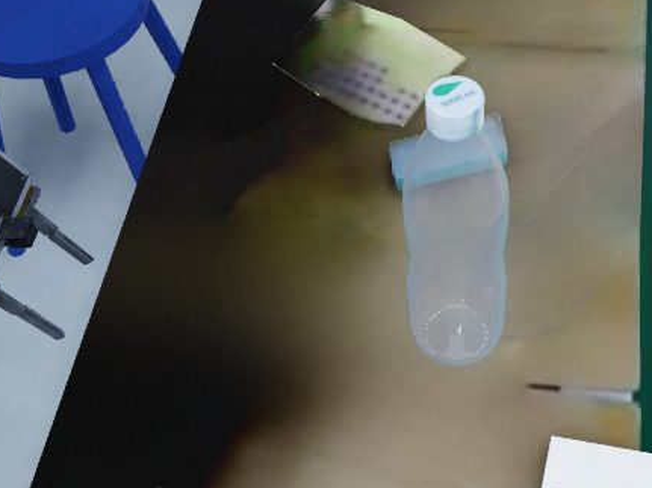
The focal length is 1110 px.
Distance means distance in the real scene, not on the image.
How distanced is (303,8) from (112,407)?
0.48m

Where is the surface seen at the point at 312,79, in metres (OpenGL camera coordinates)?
(-0.011, 0.157, -1.080)

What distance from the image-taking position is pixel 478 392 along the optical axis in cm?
85.1

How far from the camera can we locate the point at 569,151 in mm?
995

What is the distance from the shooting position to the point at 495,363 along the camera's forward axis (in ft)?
2.84

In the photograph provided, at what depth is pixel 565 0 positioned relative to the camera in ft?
3.67

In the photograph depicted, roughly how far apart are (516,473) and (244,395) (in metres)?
0.22

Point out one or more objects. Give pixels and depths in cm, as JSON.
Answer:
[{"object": "clear bottle", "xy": [469, 290], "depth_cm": 78.0}, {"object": "white block", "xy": [604, 487], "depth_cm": 77.0}]

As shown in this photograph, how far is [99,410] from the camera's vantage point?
0.88 metres

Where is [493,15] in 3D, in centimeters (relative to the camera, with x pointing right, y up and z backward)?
(16.9, 22.7, -111.5)

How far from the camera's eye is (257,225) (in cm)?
97.7

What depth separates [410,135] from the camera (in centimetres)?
102.6

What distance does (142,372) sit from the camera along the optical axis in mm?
894
